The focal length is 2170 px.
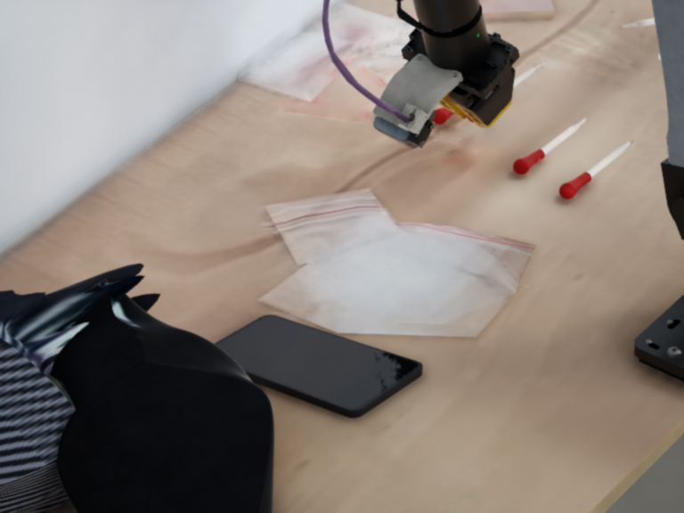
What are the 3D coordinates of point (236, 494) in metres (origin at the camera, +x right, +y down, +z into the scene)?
(-0.076, 0.172, 1.574)

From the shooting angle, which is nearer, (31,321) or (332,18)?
(31,321)

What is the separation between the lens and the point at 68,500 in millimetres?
1659

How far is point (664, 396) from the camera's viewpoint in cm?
175.7

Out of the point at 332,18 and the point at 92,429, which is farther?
the point at 332,18

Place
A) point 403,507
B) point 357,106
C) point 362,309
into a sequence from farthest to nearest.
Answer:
1. point 357,106
2. point 362,309
3. point 403,507

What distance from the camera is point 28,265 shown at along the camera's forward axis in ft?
6.255

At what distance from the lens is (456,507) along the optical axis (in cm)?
165.5

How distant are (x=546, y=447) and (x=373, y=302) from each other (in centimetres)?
22.5

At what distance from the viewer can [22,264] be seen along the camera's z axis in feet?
6.262

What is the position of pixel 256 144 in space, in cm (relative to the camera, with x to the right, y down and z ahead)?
(-8.1, -10.6, 205.8)

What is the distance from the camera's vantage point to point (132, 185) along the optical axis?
200.5 centimetres

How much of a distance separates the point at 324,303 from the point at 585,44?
0.503m

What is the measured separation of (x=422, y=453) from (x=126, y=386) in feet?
0.892

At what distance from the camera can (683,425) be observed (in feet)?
5.709

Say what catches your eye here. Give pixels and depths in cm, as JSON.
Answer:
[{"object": "tube", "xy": [608, 158], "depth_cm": 201.9}, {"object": "large zip bag", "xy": [381, 271], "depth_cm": 188.7}]

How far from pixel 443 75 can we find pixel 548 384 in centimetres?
32.2

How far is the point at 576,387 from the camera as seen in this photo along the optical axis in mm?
1767
